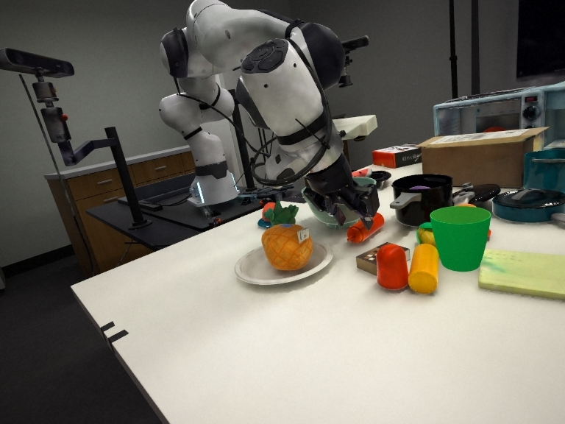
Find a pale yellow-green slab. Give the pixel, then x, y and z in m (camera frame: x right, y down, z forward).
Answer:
(494, 266), at (0.294, 0.076, 0.450)

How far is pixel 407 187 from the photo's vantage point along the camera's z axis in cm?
72.0

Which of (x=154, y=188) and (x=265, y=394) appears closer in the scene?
(x=265, y=394)

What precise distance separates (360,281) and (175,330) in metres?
0.277

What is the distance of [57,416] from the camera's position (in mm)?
1364

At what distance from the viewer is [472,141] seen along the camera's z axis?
0.818 metres

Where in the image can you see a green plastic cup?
(466, 241)

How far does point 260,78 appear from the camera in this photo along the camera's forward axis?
40.3cm

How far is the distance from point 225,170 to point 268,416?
0.949 meters

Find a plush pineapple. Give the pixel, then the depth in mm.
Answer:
[285, 244], 521 mm

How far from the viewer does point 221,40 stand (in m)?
0.616

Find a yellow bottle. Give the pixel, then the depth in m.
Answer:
(428,283), 0.425 m

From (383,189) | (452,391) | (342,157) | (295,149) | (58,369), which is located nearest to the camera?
(452,391)

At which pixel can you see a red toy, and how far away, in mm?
(395, 258), 436 mm

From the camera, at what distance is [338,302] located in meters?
0.451

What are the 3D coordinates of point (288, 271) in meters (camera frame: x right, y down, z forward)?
(0.011, 0.103, 0.559)

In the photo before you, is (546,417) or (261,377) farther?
(261,377)

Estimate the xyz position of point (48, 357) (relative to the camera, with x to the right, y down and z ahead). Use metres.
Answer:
(-1.287, 0.798, 1.781)

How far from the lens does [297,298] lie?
47.8 centimetres

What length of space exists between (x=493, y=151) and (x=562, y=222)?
0.882 feet

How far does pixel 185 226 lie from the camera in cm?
111.0

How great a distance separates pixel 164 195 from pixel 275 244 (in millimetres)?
1306
